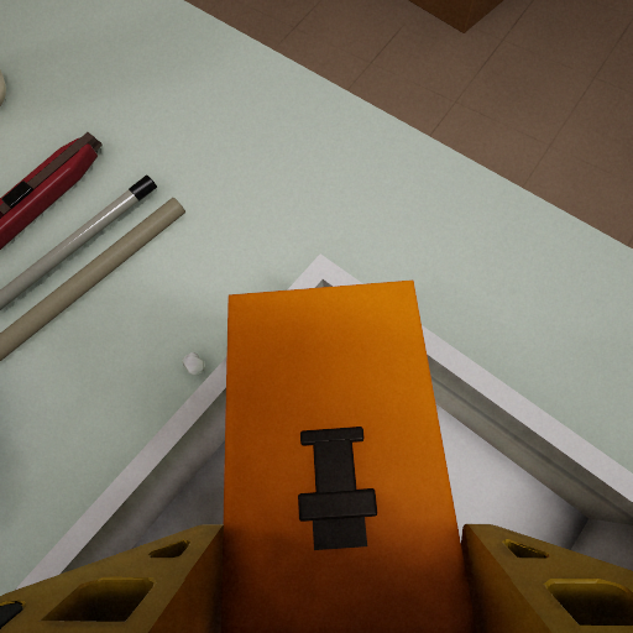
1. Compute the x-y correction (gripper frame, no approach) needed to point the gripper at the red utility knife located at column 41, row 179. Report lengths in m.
0.174 m to the left / 0.062 m up
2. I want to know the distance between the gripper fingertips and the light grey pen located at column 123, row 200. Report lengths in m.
0.234 m
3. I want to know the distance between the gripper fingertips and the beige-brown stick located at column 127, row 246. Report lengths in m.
0.209 m
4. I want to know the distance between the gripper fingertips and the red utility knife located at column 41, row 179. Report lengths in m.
0.271 m
